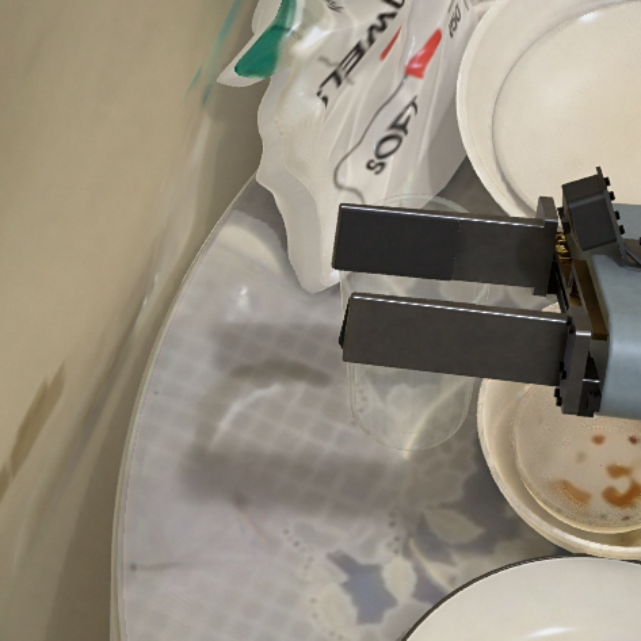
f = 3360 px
### does the surface at (584, 506) sit further than 78 centimeters away from the lens
Return a boolean.
True

### How far is the surface at (319, 88) from me, looking through this camera?
~164 centimeters

### How far would I have to move to get from the surface at (588, 474) to the surface at (595, 225) in a straight line?
~25 centimeters

